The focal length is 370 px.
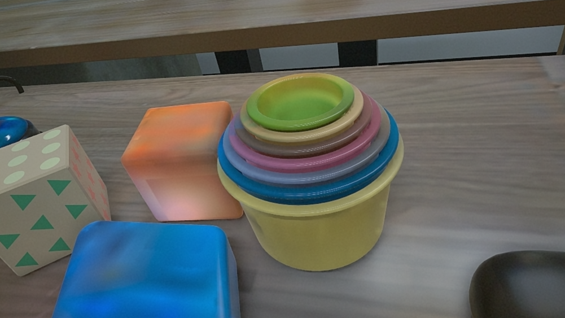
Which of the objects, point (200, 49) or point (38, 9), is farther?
point (38, 9)

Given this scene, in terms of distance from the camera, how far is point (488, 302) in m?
0.142

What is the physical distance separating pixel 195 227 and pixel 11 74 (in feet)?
4.252

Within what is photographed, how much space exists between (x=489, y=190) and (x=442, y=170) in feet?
0.094

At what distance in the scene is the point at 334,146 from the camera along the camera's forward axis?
15.0 centimetres

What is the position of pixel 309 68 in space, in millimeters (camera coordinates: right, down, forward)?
(149, -512, 2094)

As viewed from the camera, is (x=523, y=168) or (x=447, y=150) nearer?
(x=523, y=168)

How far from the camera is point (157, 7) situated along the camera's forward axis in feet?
1.738

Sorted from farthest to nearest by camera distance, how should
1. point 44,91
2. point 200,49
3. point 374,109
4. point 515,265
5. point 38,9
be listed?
point 38,9
point 44,91
point 200,49
point 374,109
point 515,265

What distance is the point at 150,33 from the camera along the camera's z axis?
43.5cm

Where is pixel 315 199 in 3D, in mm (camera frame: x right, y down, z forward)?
(13, 17, 153)

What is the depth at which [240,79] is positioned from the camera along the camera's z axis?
1.270 feet

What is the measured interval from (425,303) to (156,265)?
0.408 feet

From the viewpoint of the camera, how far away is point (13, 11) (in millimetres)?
714

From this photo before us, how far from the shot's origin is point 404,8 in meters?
0.352

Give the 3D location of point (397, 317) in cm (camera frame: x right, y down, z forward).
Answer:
(5.0, 7.0, 16.4)

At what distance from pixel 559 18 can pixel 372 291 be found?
0.997 ft

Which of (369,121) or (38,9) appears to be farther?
(38,9)

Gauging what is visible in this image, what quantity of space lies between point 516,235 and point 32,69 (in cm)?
144.4

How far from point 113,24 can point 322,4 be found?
0.287 m

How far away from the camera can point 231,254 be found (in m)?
0.187

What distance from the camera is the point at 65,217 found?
0.708ft

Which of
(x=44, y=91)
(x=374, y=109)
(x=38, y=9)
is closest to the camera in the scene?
(x=374, y=109)
